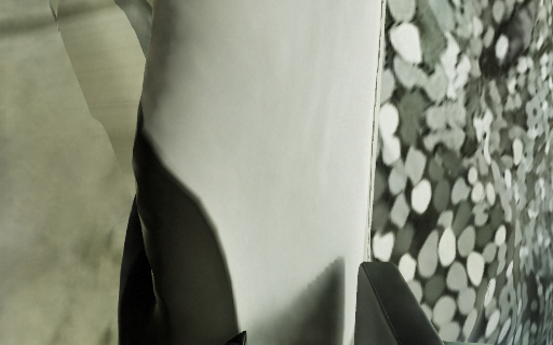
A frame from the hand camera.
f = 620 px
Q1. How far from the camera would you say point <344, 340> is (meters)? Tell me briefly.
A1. That's 0.122 meters.

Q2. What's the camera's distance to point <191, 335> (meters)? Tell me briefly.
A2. I'd estimate 0.076 meters.

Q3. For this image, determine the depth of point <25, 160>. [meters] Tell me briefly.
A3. Point <25, 160> sits about 0.252 meters away.

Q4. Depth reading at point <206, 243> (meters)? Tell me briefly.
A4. It's about 0.075 meters away.

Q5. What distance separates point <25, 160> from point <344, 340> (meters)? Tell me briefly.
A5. They're about 0.179 meters apart.

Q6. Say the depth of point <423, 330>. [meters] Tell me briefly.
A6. Maybe 0.083 meters.

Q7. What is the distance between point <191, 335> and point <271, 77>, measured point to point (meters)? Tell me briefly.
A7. Close to 0.034 meters.

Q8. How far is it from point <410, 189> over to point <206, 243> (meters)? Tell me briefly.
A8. About 0.651 meters.

